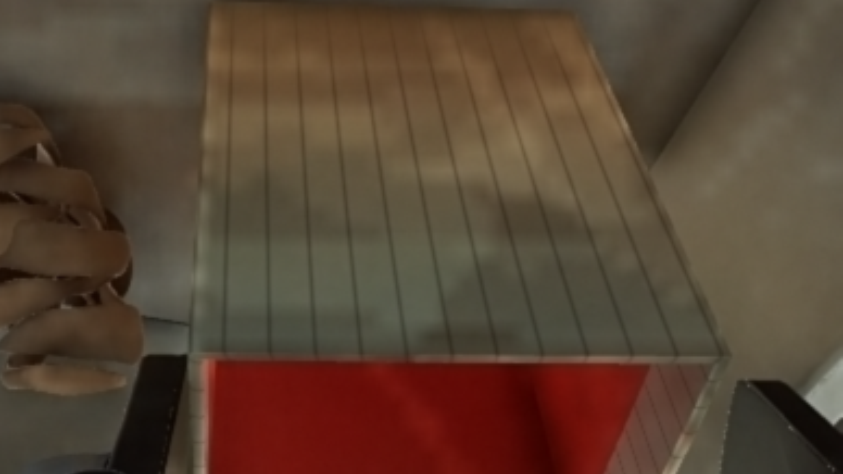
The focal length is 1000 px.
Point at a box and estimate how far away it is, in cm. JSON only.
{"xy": [476, 227], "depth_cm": 14.7}
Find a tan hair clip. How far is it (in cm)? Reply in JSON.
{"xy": [48, 255], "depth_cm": 19.3}
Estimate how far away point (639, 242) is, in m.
0.146
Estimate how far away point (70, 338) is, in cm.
19.2
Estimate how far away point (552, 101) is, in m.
0.172
